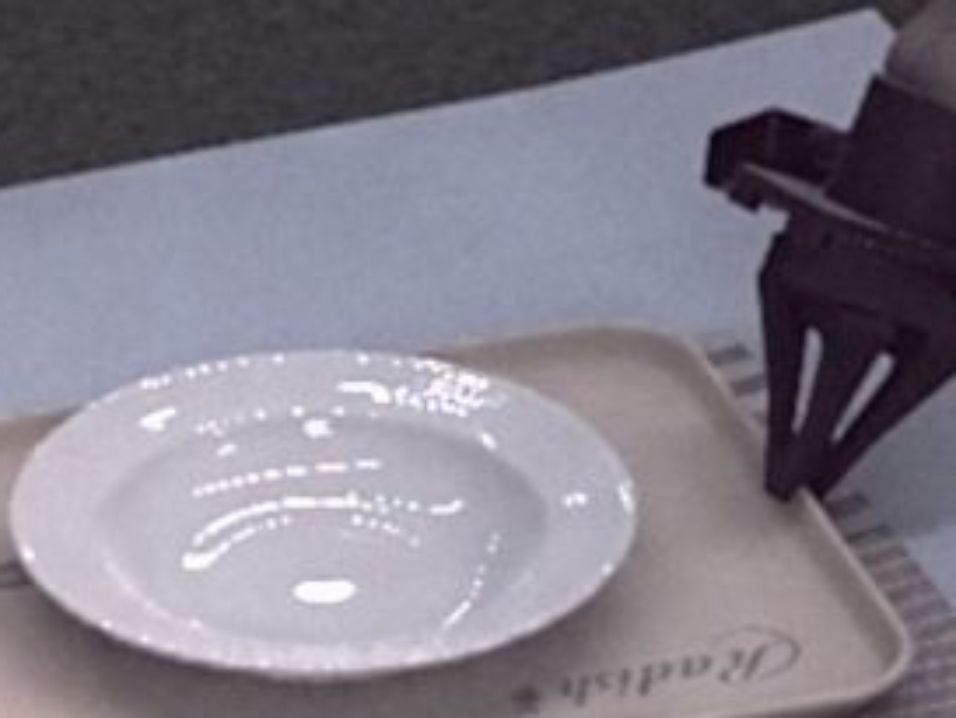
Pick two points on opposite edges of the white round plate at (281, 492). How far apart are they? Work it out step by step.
Real span ≈ 21.0 cm
Edge pixels: (7, 516), (636, 516)
Span in the image = 636 - 7 = 629 px
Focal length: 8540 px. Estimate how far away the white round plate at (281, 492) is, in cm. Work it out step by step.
Distance from the camera = focal length * real span / span in the image = 8540 * 21.0 / 629 = 285.1 cm
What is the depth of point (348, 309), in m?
3.08
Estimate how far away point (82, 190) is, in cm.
316.3
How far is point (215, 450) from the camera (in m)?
2.92
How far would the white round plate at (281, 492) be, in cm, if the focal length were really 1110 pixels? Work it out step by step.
Distance from the camera = focal length * real span / span in the image = 1110 * 21.0 / 629 = 37.1 cm
